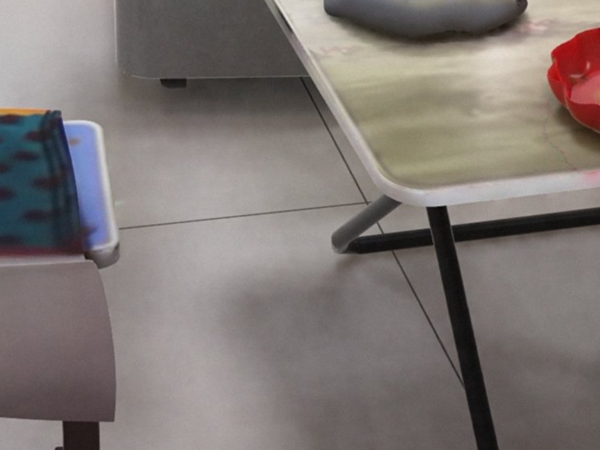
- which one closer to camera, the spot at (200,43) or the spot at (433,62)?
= spot at (433,62)
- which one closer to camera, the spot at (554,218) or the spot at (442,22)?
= spot at (442,22)
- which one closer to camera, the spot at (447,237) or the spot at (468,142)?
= spot at (468,142)
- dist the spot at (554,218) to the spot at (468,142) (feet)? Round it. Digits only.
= 3
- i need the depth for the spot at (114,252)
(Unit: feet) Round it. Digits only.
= 7
